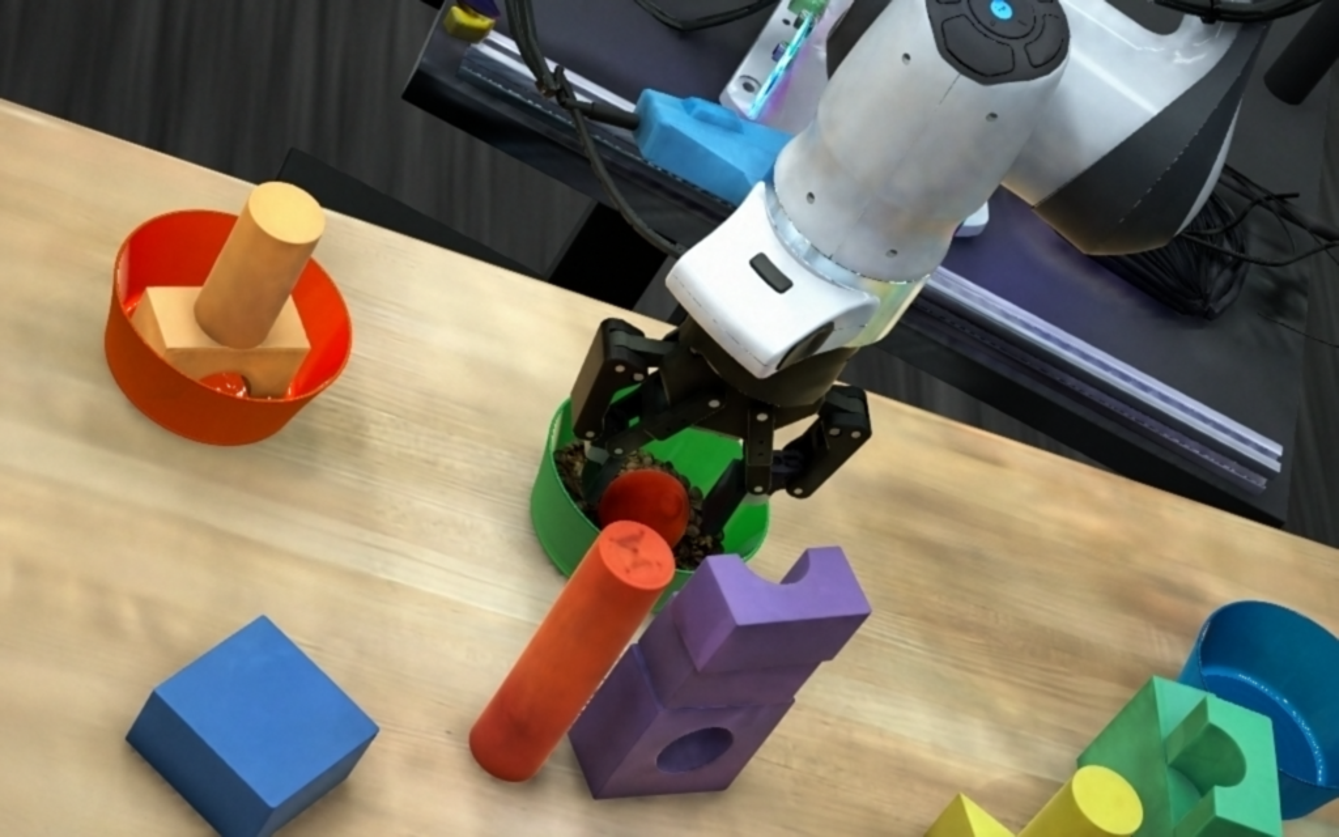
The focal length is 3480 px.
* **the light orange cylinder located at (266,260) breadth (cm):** 4
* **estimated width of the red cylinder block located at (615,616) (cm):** 4
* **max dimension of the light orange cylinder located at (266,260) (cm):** 9
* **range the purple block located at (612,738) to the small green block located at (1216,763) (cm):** 30
